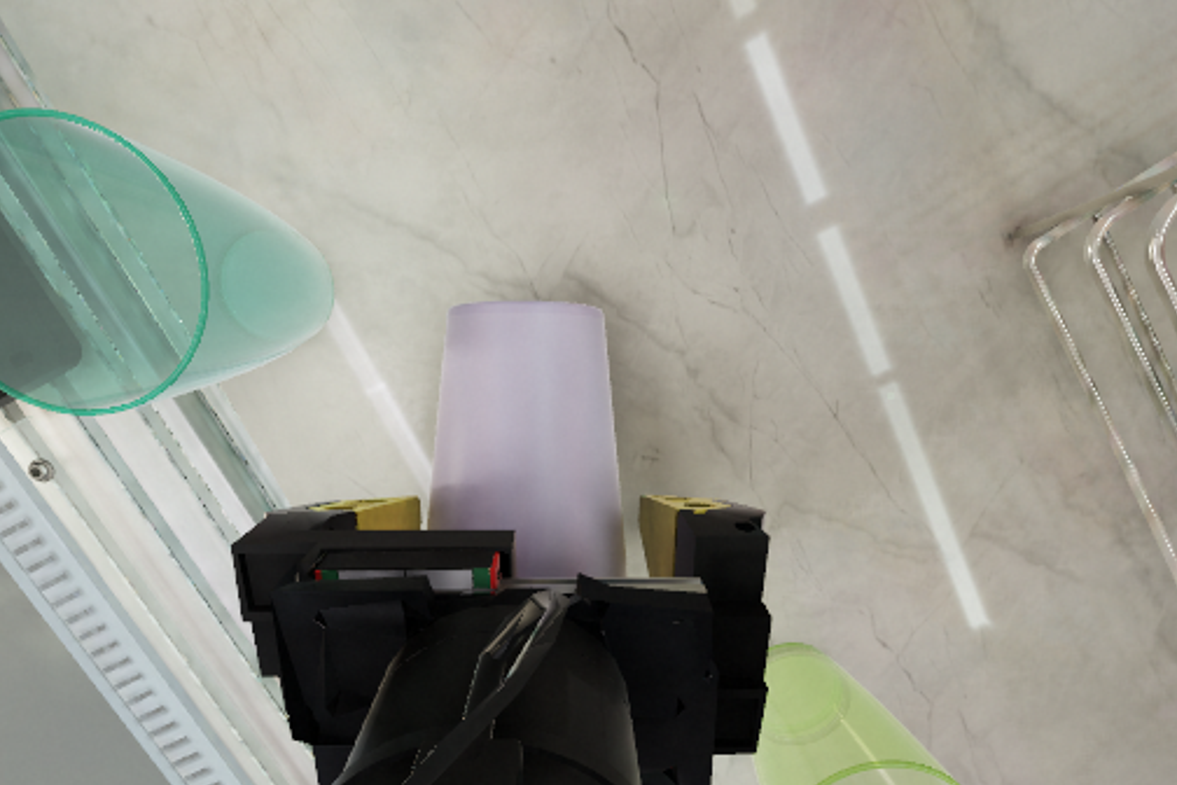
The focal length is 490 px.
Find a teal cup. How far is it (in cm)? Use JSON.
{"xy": [87, 253], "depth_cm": 16.8}
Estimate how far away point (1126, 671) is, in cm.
25.4
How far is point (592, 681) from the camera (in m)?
0.095
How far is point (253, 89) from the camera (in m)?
0.208
